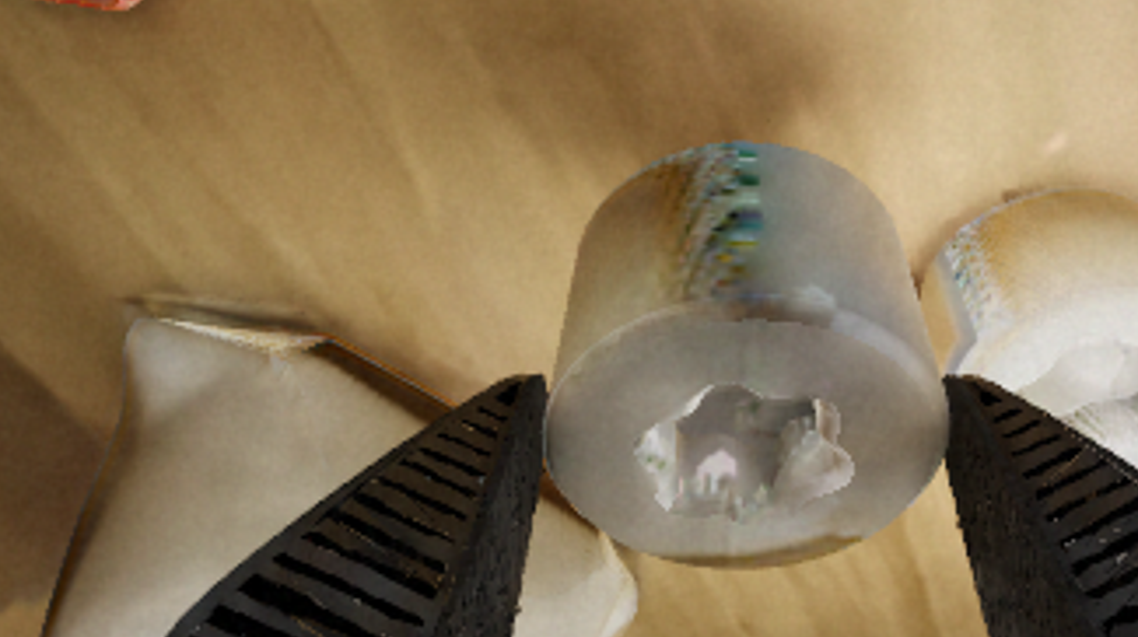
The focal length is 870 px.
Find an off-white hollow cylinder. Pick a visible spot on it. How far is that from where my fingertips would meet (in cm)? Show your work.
Where the fingertips would meet: pixel (742, 370), depth ≈ 12.9 cm
Off-white hollow cylinder: pixel (824, 383), depth ≈ 10.9 cm
Forward = object depth - fingertip depth = 10.9 - 12.9 = -2.0 cm
Right of the fingertips ≈ 0.9 cm
Down from the fingertips ≈ -0.2 cm
Straight-line distance = √(forward² + right² + down²) = √((-2.0)² + 0.9² + (-0.2)²) = 2.2 cm
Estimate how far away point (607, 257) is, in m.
0.12
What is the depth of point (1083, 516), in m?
0.10
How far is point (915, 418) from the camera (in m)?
0.11
